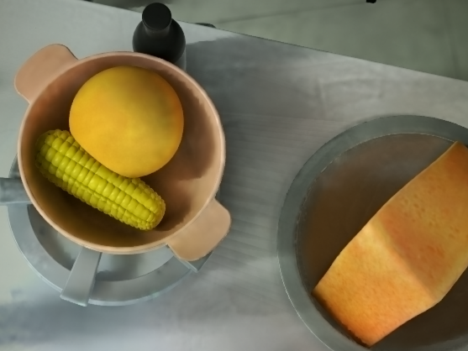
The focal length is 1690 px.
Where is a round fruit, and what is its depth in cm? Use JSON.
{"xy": [123, 107], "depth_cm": 95.7}
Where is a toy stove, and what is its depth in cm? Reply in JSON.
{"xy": [131, 291], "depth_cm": 101.9}
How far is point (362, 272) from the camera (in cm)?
99.4
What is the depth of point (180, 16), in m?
2.009
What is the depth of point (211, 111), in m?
0.977
